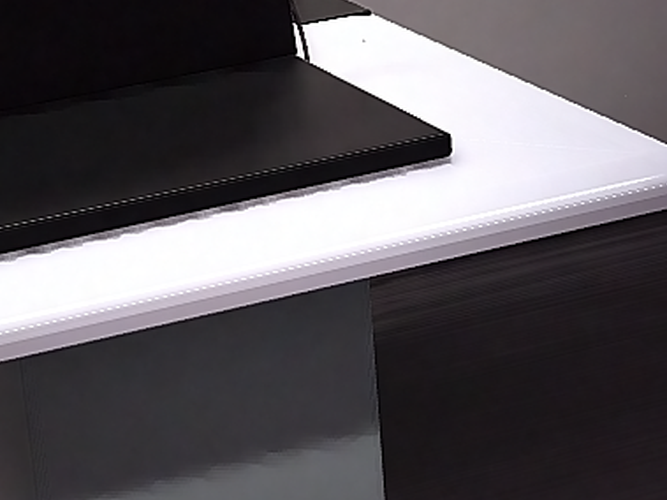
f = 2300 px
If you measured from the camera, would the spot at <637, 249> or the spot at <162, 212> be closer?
The spot at <162, 212>.
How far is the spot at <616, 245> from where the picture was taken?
358 cm.
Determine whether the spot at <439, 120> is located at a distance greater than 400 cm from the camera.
No.
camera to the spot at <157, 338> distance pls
167 cm.
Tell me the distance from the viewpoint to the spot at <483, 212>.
161 cm.
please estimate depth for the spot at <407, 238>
158 cm.
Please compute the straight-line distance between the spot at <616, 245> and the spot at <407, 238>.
204 cm.
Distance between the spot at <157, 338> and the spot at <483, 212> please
26 cm.
